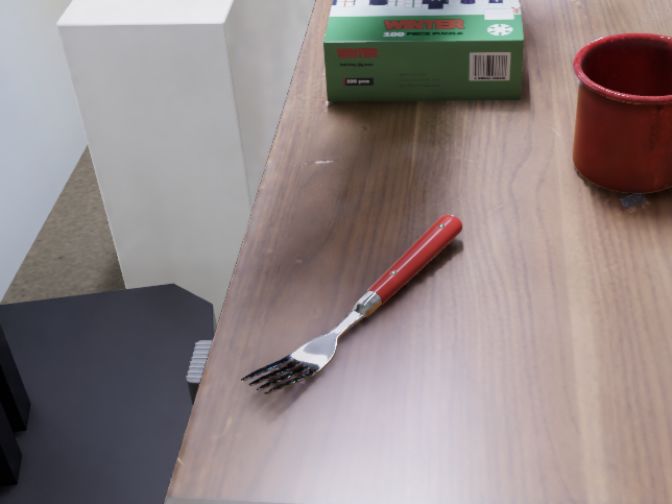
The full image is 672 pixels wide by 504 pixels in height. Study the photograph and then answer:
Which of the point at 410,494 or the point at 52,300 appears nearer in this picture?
the point at 410,494

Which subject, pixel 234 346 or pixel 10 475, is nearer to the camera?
pixel 234 346

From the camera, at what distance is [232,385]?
1.903ft

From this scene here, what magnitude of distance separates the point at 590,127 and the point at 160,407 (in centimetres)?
89.5

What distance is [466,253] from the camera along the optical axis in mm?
659

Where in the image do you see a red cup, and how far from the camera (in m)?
[621, 76], 0.723 m

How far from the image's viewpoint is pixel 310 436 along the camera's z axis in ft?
1.79

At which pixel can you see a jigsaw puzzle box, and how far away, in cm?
(385, 39), 78.4 cm

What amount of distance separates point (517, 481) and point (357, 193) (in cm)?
27.1

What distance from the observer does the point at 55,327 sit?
1559 mm

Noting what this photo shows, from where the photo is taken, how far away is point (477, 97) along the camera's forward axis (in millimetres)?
803

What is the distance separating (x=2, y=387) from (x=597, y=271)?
3.109 feet

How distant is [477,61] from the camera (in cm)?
78.3

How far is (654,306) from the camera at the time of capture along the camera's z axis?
608 millimetres

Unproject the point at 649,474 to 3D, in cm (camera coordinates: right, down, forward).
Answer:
(16.0, 11.3, 51.2)

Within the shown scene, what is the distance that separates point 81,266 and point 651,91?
5.090 ft

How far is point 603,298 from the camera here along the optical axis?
2.020 ft

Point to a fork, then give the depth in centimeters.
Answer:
[321,346], 59.5 centimeters

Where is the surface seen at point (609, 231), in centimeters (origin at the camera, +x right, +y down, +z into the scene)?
(18.2, -1.4, 66.6)

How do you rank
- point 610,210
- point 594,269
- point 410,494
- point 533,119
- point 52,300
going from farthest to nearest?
point 52,300 > point 533,119 > point 610,210 > point 594,269 > point 410,494
